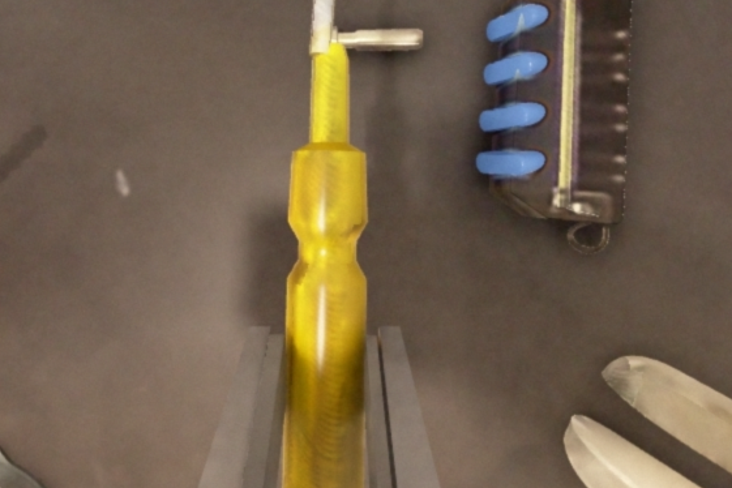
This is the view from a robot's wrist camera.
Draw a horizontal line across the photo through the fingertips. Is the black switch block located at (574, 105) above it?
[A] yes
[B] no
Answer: A
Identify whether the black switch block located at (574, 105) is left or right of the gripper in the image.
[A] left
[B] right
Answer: B
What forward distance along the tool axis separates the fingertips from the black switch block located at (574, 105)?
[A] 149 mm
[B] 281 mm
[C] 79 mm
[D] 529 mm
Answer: C
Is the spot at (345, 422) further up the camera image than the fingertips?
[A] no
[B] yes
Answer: A
